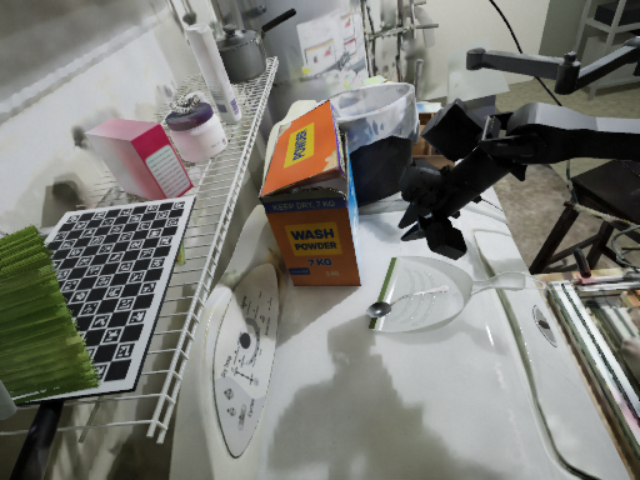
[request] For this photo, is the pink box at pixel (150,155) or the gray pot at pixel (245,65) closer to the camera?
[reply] the pink box
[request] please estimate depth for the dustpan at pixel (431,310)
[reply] 70.4 centimetres
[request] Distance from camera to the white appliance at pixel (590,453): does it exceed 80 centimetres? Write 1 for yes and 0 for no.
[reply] 0
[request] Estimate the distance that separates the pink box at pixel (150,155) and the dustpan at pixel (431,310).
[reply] 59.6 centimetres
